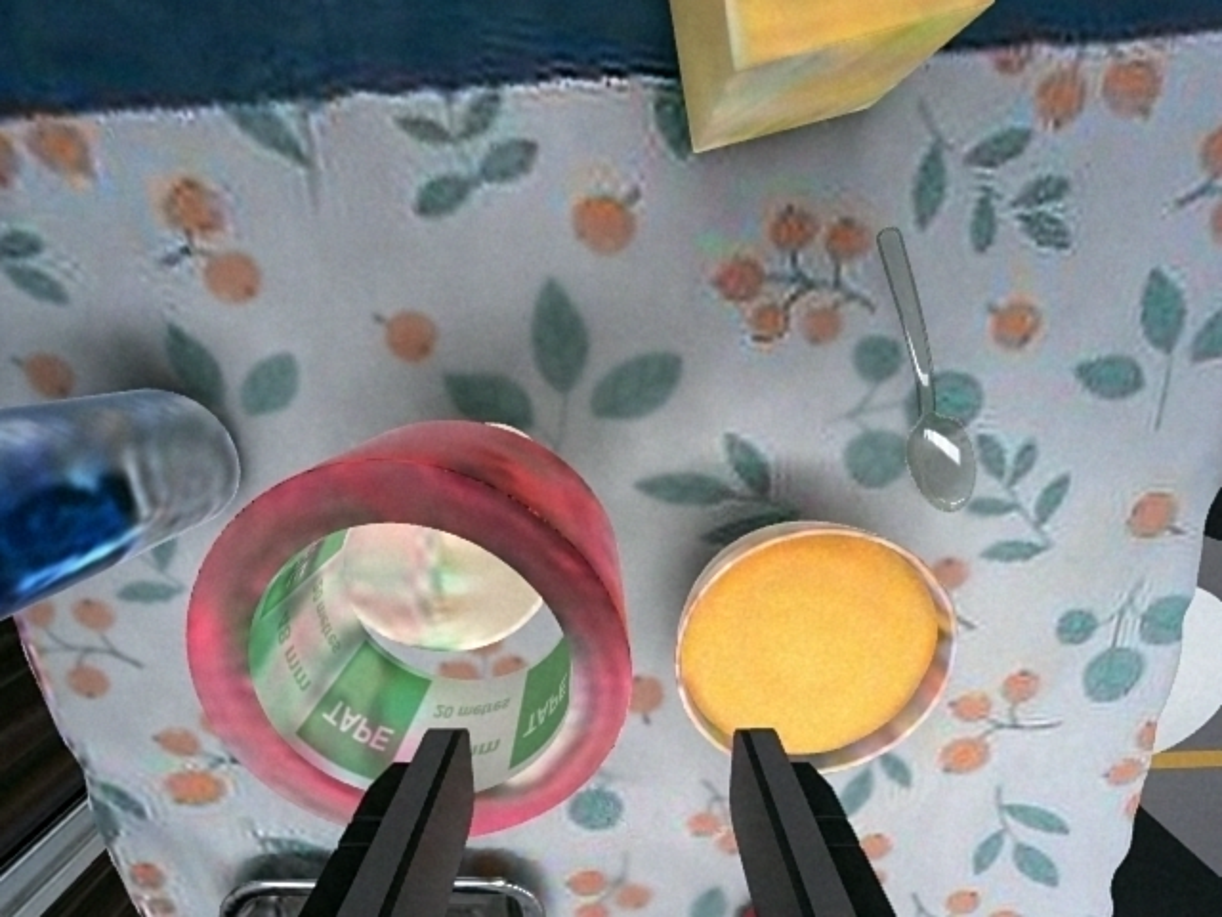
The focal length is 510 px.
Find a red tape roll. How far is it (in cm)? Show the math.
Pixel: (243, 627)
Edges: (187, 658), (626, 608)
Span in pixels = sqrt((626 - 187)**2 + (658 - 608)**2) = 442 px
Physical span ~ 10.5 cm
Depth = focal length * physical span / span in pixels = 510 * 10.5 / 442 = 12.1 cm
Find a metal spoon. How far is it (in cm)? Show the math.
Pixel: (946, 467)
Edges: (883, 229), (953, 511)
Span in pixels = sqrt((953 - 883)**2 + (511 - 229)**2) = 291 px
Physical span ~ 13.4 cm
Depth = focal length * physical span / span in pixels = 510 * 13.4 / 291 = 23.5 cm
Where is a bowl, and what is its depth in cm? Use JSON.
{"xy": [760, 539], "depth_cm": 20.0}
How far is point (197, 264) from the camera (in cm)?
21.8
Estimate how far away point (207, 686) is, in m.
0.12
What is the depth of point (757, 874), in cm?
8.1
